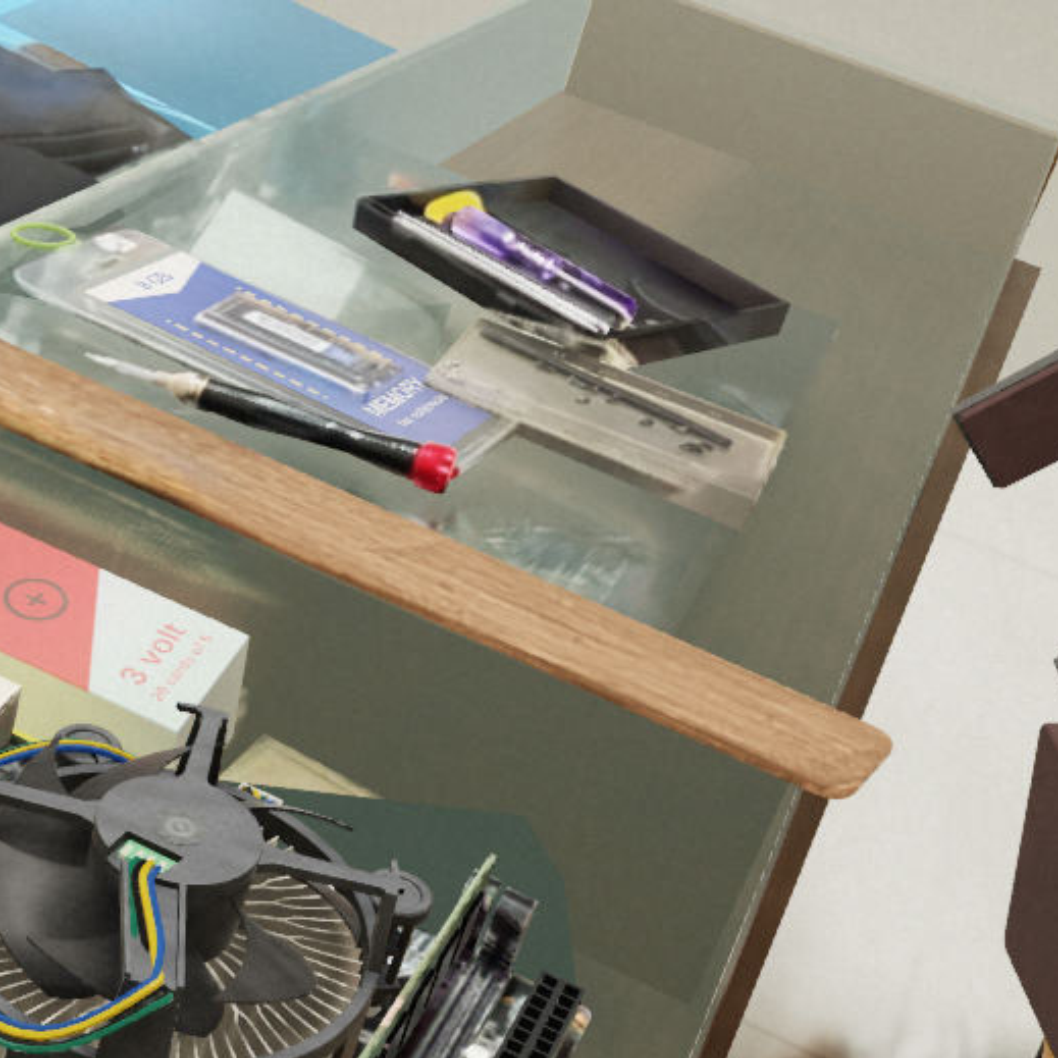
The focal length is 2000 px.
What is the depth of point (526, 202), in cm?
93.2
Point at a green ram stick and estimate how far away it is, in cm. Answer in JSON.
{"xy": [447, 946], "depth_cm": 41.6}
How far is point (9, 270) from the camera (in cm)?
71.6
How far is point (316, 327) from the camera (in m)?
0.74
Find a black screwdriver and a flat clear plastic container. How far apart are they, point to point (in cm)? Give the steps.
Black screwdriver: at (359, 443), depth ~ 65.5 cm
Flat clear plastic container: at (549, 412), depth ~ 71.6 cm
Difference in the image plane ~ 6.9 cm
Depth difference = 71.6 - 65.5 = 6.1 cm
Distance = sqrt(difference in the image plane**2 + depth difference**2) = sqrt(6.9**2 + 6.1**2) = 9.2 cm
